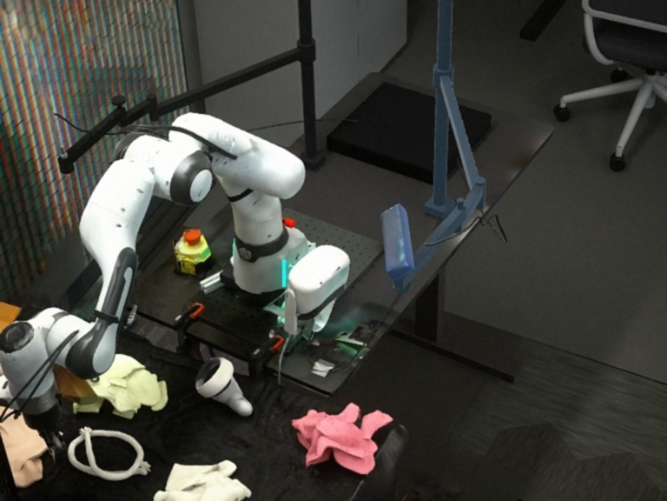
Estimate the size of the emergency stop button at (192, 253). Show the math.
Actual span: about 12.7 cm
Opposite edges: (188, 228), (197, 279)
Span in pixels = sqrt((197 - 188)^2 + (279 - 228)^2) = 52 px
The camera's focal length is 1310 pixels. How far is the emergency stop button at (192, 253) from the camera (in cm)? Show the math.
Distance = focal length * actual span / span in pixels = 1310 * 12.7 / 52 = 319.9 cm
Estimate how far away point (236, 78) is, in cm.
325.1
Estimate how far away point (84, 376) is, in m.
2.48
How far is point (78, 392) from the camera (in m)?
2.56
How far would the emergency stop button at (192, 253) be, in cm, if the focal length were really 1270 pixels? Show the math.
Distance = focal length * actual span / span in pixels = 1270 * 12.7 / 52 = 310.2 cm
